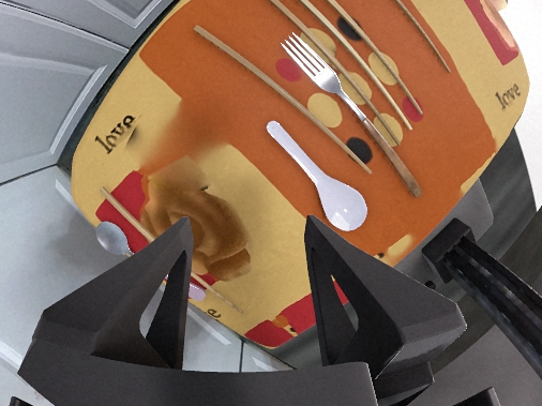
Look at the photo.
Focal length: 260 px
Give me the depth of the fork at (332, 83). around 233 millimeters
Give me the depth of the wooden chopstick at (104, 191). around 259 millimeters
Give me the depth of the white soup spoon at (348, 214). around 274 millimeters
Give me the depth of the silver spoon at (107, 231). around 280 millimeters
